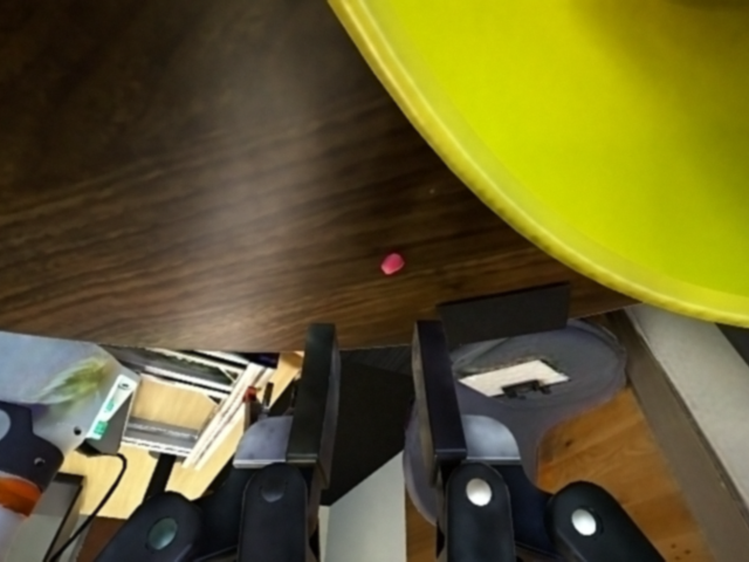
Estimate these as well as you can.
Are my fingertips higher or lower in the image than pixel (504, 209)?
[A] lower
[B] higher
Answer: [A] lower
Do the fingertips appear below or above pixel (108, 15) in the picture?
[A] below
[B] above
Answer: [A] below
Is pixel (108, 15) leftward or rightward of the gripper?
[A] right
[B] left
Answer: [B] left
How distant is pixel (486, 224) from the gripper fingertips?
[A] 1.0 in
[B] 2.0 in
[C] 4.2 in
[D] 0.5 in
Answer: [B] 2.0 in
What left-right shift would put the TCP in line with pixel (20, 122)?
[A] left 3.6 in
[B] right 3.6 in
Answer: [A] left 3.6 in
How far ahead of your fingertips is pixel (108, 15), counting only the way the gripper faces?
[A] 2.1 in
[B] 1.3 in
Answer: [B] 1.3 in
